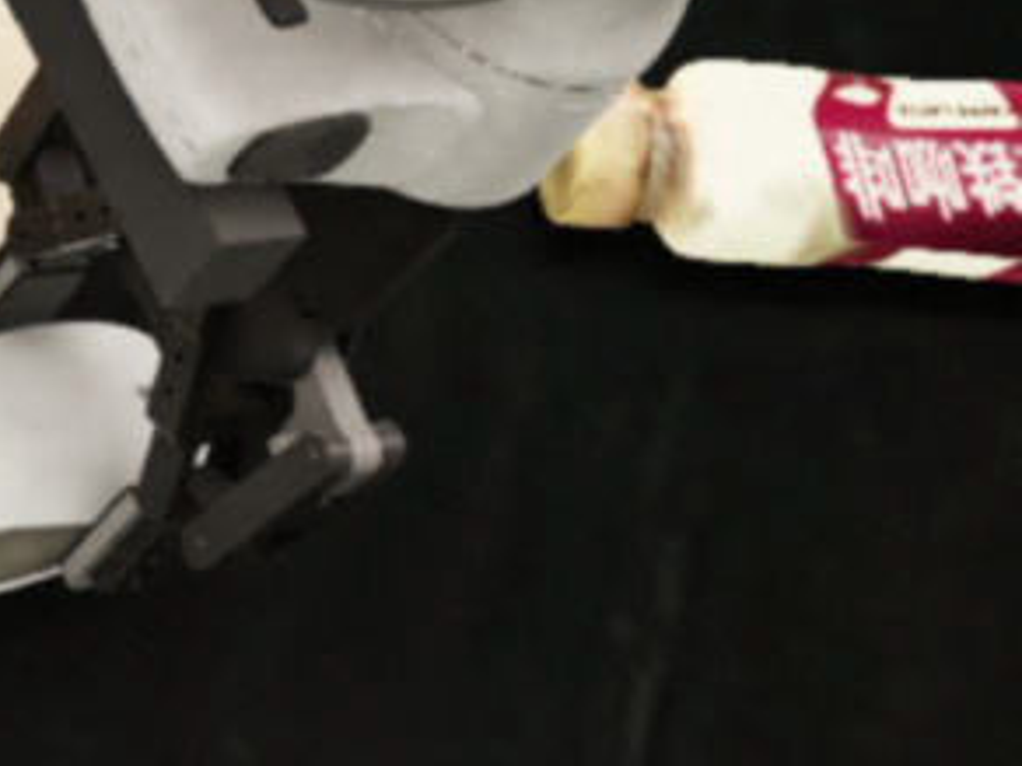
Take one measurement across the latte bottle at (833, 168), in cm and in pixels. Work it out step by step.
Real size ≈ 5.2 cm
Opposite edges: (826, 265), (840, 73)
Size in the image = √((840 - 826)² + (265 - 73)²) = 193 px
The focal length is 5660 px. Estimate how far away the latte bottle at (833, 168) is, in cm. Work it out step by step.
Distance from the camera = focal length · real size / size in the image = 5660 · 5.2 / 193 = 152.5 cm
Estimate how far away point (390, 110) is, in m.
1.224
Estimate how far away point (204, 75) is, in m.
1.211
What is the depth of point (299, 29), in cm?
122.3
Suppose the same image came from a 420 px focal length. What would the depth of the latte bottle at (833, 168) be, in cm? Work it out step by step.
Distance from the camera = focal length · real size / size in the image = 420 · 5.2 / 193 = 11.3 cm
